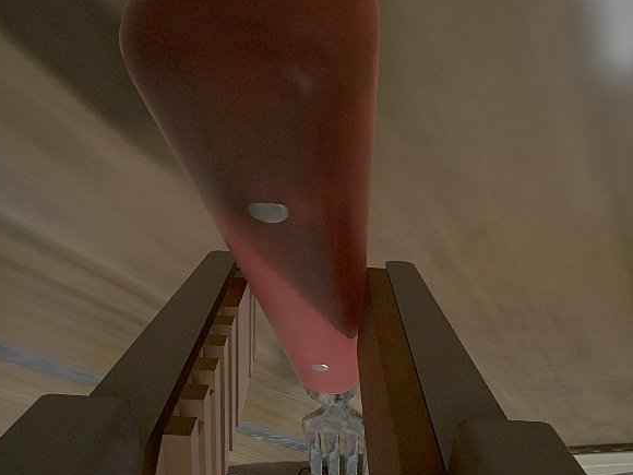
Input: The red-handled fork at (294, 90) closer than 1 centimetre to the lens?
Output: No
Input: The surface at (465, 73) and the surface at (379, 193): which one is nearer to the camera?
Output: I'd say the surface at (465, 73).
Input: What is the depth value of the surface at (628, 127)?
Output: I'd estimate 7.0 centimetres.
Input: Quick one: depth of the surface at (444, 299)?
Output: It's 12.1 centimetres away.
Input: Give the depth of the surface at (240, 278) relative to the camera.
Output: It's roughly 6.1 centimetres from the lens.
